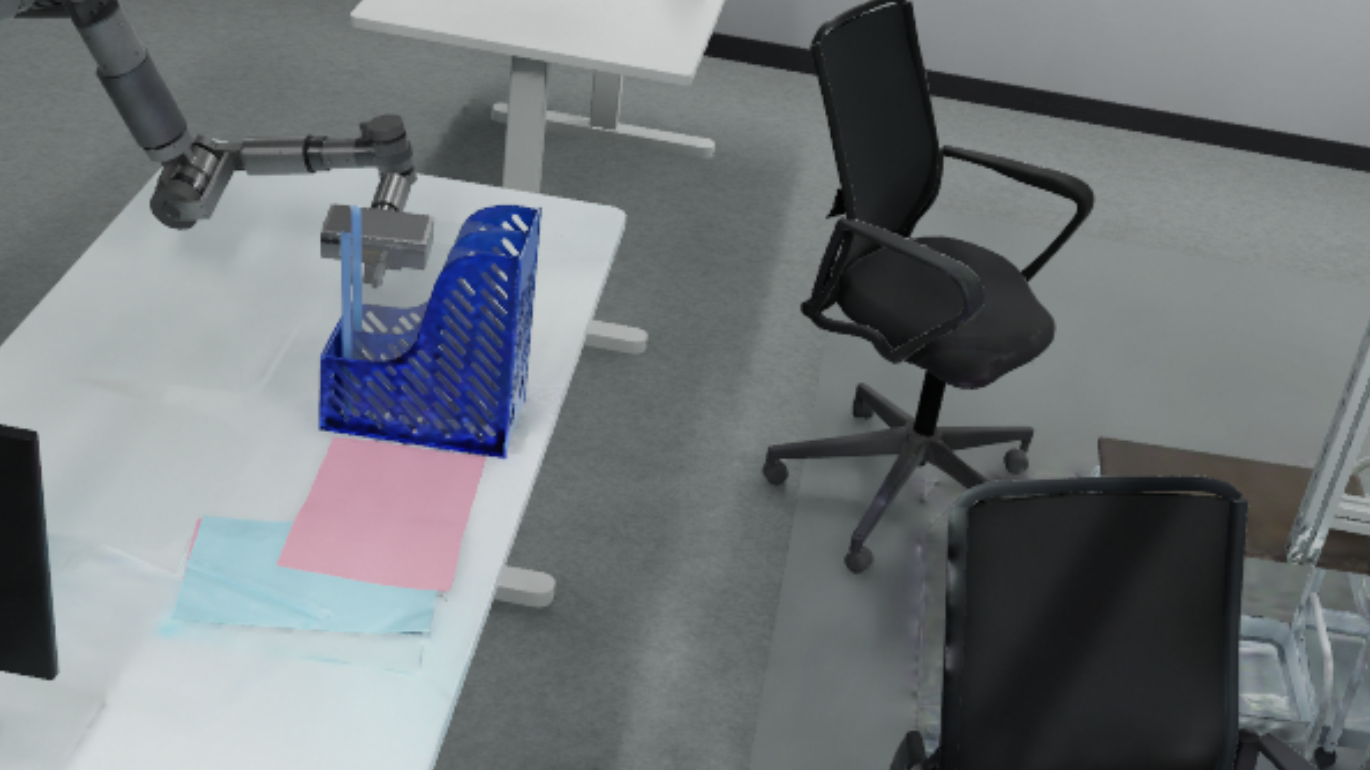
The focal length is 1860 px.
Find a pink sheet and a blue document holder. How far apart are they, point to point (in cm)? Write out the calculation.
Pink sheet: at (370, 526), depth ≈ 243.1 cm
Blue document holder: at (517, 370), depth ≈ 259.6 cm
Gap in the image plane ≈ 27.9 cm
Depth gap = 259.6 − 243.1 = 16.5 cm
Straight-line distance = √(gap in the image plane² + depth gap²) = √(27.9² + 16.5²) = 32.4 cm
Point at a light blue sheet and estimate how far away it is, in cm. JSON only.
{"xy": [250, 552], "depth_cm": 235.8}
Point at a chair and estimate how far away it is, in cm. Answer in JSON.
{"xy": [923, 319], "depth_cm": 362.8}
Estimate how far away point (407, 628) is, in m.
2.265
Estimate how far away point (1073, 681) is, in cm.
231.7
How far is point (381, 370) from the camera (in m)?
2.551
